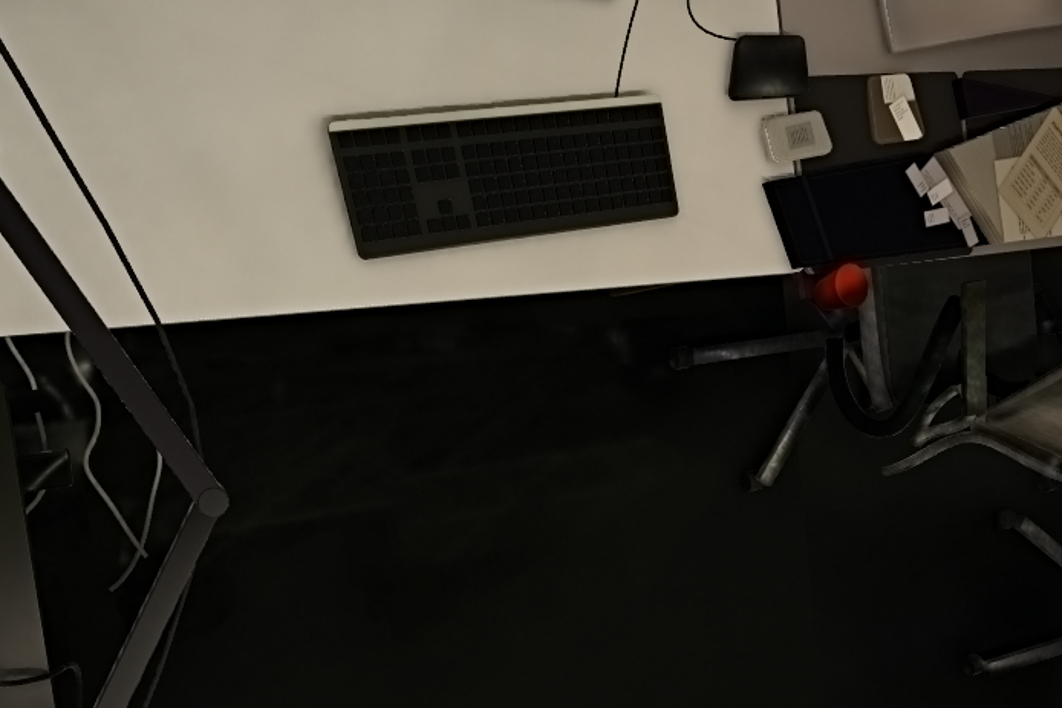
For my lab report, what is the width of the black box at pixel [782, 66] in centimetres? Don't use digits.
Nine centimetres
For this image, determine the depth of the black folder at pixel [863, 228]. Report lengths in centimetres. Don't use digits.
One hundred thirty-six centimetres
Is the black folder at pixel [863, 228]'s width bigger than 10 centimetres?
Yes
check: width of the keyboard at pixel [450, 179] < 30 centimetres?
Yes
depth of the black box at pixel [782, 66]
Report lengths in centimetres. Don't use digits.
One hundred twenty-nine centimetres
